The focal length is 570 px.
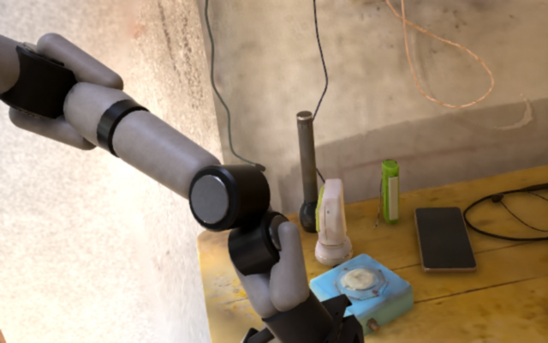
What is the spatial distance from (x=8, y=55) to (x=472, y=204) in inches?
28.96

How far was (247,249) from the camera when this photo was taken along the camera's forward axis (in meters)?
0.556

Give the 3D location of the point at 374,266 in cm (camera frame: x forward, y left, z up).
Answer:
(80.6, -14.1, -13.3)

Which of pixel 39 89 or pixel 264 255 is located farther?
pixel 39 89

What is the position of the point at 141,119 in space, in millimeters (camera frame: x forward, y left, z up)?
(610, 141, 55)

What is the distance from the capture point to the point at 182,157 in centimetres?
57.4

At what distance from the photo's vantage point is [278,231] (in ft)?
1.830

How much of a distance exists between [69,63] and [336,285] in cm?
43.8

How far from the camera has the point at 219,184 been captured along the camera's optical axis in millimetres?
536

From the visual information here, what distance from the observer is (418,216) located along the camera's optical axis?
0.950 m

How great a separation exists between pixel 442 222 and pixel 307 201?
0.718 ft

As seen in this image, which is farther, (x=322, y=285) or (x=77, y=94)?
(x=322, y=285)

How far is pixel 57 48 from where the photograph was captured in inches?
25.57

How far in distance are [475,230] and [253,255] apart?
19.26 inches

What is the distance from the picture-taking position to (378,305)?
0.738 m

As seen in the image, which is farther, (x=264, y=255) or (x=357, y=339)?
(x=357, y=339)

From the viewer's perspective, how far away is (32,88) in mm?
632
